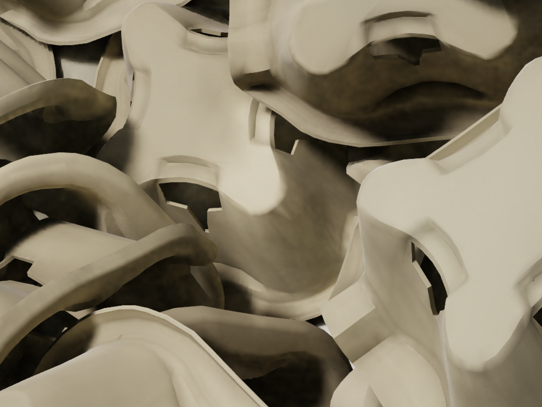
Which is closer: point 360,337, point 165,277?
Point 360,337.
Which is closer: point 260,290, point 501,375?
Point 501,375.
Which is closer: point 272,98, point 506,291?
Point 506,291.
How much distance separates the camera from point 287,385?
Roughly 551 millimeters.
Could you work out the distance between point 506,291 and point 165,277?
Roughly 154 millimeters.
